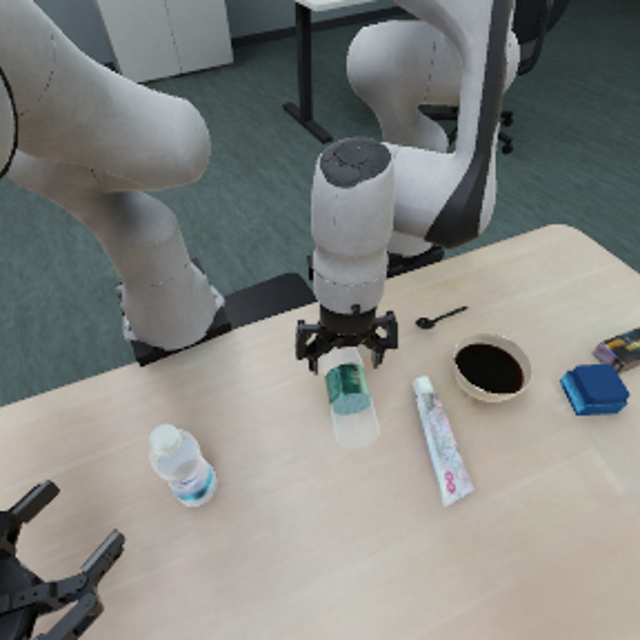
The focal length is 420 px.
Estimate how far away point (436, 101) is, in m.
0.653
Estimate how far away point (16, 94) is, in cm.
30.7
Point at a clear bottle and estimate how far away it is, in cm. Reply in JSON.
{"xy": [350, 434], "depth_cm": 57.8}
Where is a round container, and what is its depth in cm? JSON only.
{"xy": [483, 376], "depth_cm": 65.5}
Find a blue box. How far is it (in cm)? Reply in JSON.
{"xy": [592, 390], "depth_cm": 61.9}
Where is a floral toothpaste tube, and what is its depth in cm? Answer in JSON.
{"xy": [445, 470], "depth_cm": 58.4}
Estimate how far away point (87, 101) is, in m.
0.373
